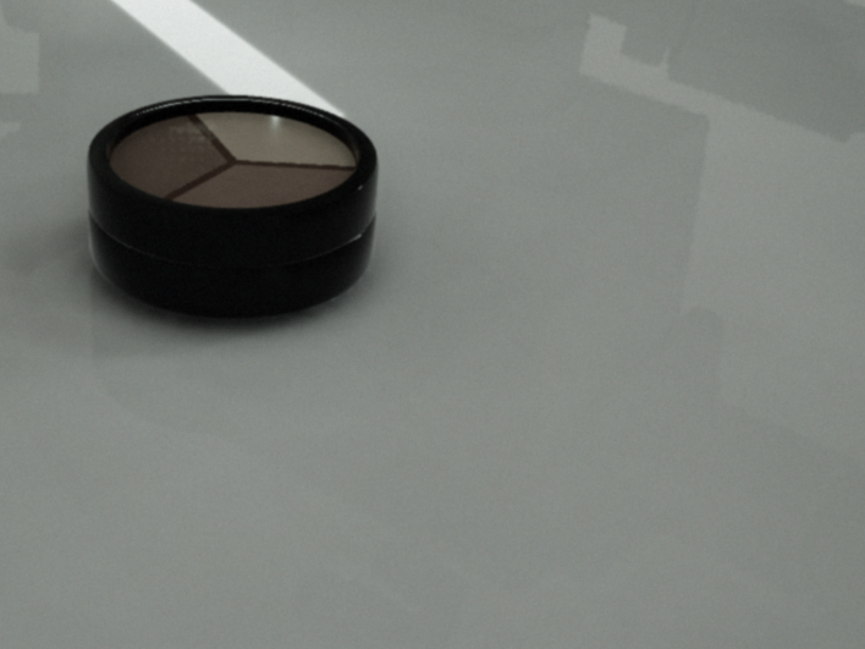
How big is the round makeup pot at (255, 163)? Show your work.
Physical size ≈ 4.8 cm
Edge pixels: (88, 206), (376, 206)
Apparent size = 376 - 88 = 288 px
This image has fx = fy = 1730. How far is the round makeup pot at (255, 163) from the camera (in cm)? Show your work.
Distance from the camera = focal length × physical size / apparent size = 1730 × 4.8 / 288 = 28.8 cm
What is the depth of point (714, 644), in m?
0.22
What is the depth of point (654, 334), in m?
0.29
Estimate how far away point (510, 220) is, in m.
0.32
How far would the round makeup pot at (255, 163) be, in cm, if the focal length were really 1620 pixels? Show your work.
Distance from the camera = focal length × physical size / apparent size = 1620 × 4.8 / 288 = 27.0 cm
